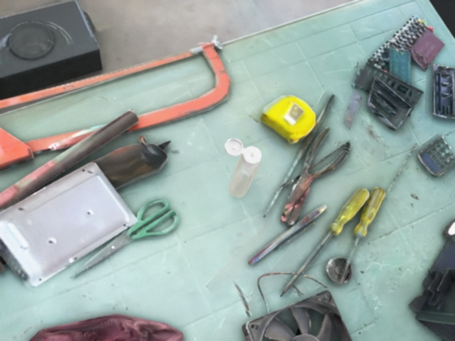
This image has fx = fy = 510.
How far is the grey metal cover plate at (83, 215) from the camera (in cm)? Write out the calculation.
Physical size ≈ 16.2 cm
Edges: (4, 259), (113, 188)
Apparent size = √((113 − 4)² + (259 − 188)²) = 130 px
Distance from the camera = focal length × physical size / apparent size = 510 × 16.2 / 130 = 63.6 cm
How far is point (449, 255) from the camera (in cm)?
73.6
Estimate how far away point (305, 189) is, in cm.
74.0
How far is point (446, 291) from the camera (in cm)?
67.0
